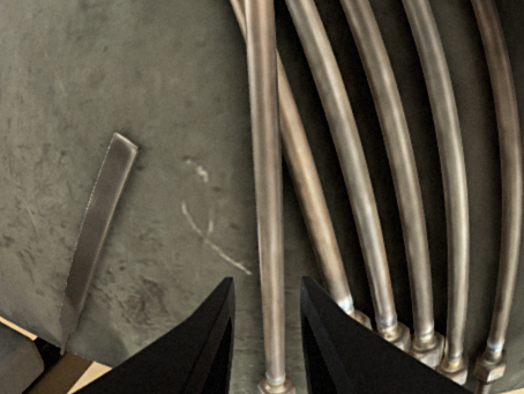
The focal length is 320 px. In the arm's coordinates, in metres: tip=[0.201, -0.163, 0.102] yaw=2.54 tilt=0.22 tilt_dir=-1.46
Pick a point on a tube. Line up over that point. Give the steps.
Tube: pixel (320, 67)
Going straight down, the gripper lands at: (280, 237)
Gap right in the picture ≈ 0.019 m
Gap up in the picture ≈ 0.081 m
Picture right, in the arm's axes = (cos(yaw), sin(yaw)) = (cos(2.54), sin(2.54)) = (-0.824, 0.566)
Picture up, in the arm's axes = (-sin(yaw), cos(yaw)) = (-0.566, -0.824)
Move = gap right × picture right + gap up × picture up = 0.019 × (-0.824, 0.566) + 0.081 × (-0.566, -0.824) = (-0.062, -0.056) m
Target = tip + move = (0.201, -0.163) + (-0.062, -0.056) = (0.139, -0.219) m
Distance to move = √((-0.062)² + (-0.056)²) = 0.084 m
Lined up before moving (within 0.02 m)? 0.084 ≥ 0.02, so no
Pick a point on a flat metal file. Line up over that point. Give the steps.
Flat metal file: pixel (98, 224)
Going straight down, the gripper lands at: (280, 237)
Gap right in the picture ≈ -0.124 m
Gap up in the picture ≈ -0.010 m (measured in the arm's xy plane; from this camera angle, the point appears above the landing spot)
Picture right, in the arm's axes = (cos(yaw), sin(yaw)) = (cos(2.54), sin(2.54)) = (-0.824, 0.566)
Picture up, in the arm's axes = (-sin(yaw), cos(yaw)) = (-0.566, -0.824)
Move = gap right × picture right + gap up × picture up = -0.124 × (-0.824, 0.566) + (-0.010) × (-0.566, -0.824) = (0.108, -0.062) m
Target = tip + move = (0.201, -0.163) + (0.108, -0.062) = (0.309, -0.225) m
Distance to move = √(0.108² + (-0.062)²) = 0.125 m
Lined up before moving (within 0.02 m)? 0.125 ≥ 0.02, so no
